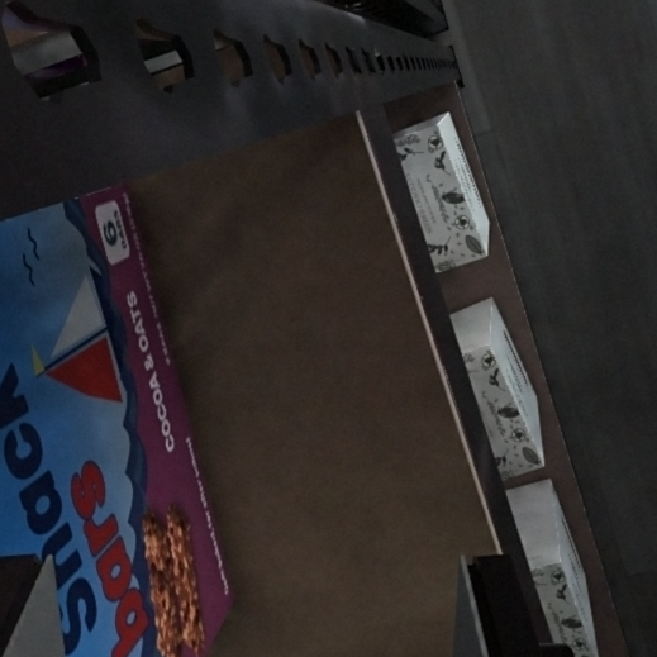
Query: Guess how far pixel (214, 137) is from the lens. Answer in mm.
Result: 147 millimetres
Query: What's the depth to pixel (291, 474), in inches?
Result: 13.1 inches
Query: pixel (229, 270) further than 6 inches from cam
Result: yes
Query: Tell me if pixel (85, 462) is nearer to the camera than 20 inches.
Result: yes
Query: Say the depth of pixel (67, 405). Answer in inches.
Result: 9.9 inches
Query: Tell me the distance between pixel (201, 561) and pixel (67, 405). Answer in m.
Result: 0.099 metres
